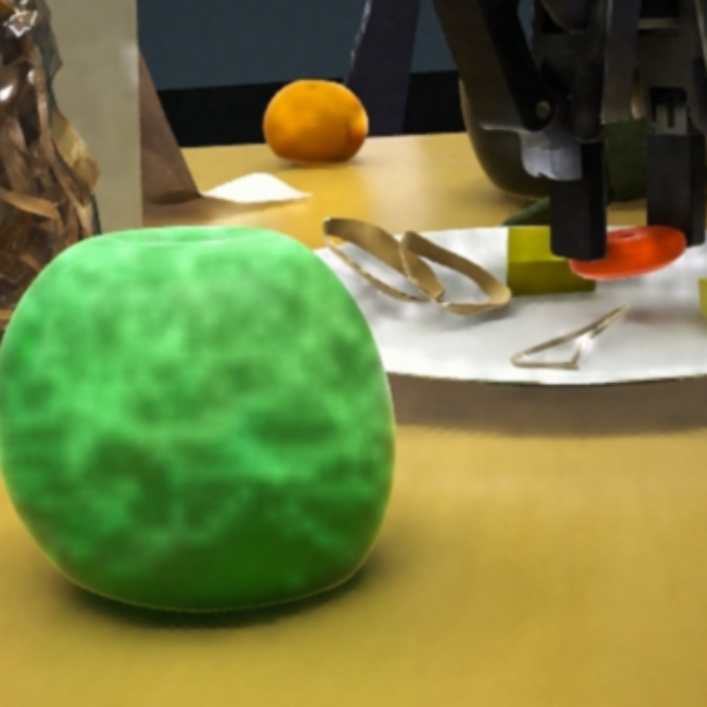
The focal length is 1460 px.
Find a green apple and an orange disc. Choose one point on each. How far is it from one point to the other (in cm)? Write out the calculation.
Green apple: pixel (179, 387), depth ≈ 25.2 cm
Orange disc: pixel (633, 248), depth ≈ 46.6 cm
Difference across the image ≈ 13.3 cm
Depth difference = 46.6 - 25.2 = 21.4 cm
Distance = √(difference across the image² + depth difference²) = √(13.3² + 21.4²) = 25.2 cm
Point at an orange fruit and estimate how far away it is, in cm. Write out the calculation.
Location: (305, 104)
Edges: (264, 122), (367, 122)
Apparent size = 367 - 264 = 103 px
True size ≈ 7.3 cm
Depth = focal length · true size / apparent size = 1460 · 7.3 / 103 = 103.5 cm
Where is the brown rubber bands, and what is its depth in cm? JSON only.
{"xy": [363, 230], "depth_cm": 53.7}
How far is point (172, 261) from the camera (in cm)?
26.2
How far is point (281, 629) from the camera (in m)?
0.26
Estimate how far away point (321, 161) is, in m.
1.04
